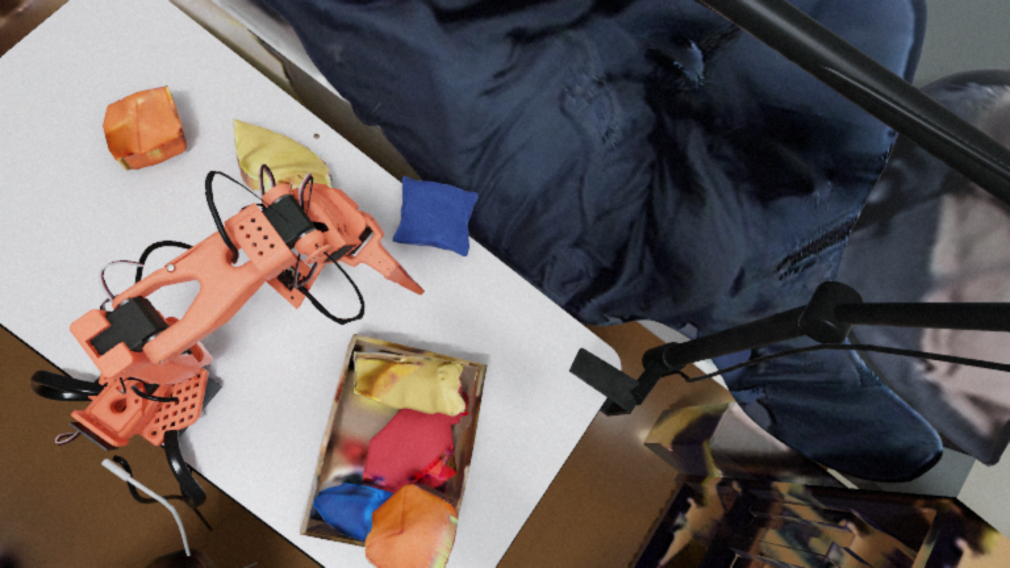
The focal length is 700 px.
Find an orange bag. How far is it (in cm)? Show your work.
Location: (414, 531)
Endpoints: (372, 525), (457, 525)
Size in pixels = 457 − 372 = 85 px
True size ≈ 8.8 cm
Depth = focal length × true size / size in pixels = 700 × 8.8 / 85 = 72.5 cm
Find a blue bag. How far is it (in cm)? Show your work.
Location: (434, 225)
Endpoints: (401, 210), (467, 222)
Size in pixels = √((467 − 401)² + (222 − 210)²) = 67 px
True size ≈ 8.2 cm
Depth = focal length × true size / size in pixels = 700 × 8.2 / 67 = 85.7 cm
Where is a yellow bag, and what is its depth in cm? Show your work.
Location: (388, 370)
Endpoints: (355, 377), (461, 389)
Size in pixels = √((461 − 355)² + (389 − 377)²) = 107 px
True size ≈ 11.6 cm
Depth = focal length × true size / size in pixels = 700 × 11.6 / 107 = 75.9 cm
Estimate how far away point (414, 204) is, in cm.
83.6
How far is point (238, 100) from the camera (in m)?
0.845
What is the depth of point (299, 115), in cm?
85.7
